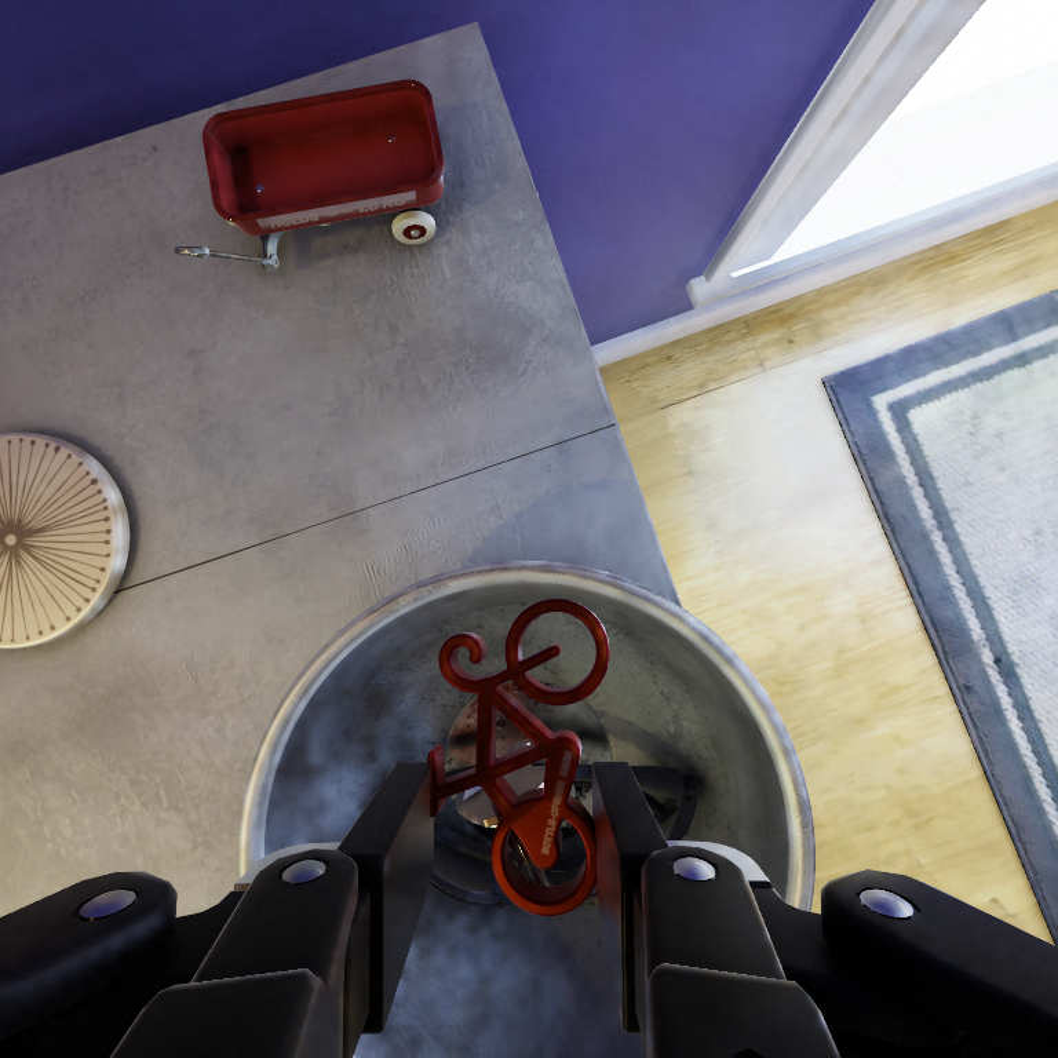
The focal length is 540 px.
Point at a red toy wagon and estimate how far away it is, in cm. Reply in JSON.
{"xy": [287, 182], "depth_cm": 24.9}
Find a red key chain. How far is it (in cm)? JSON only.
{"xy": [522, 810], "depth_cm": 9.9}
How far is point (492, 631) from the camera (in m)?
0.246
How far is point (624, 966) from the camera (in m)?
0.068
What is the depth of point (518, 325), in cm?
27.2
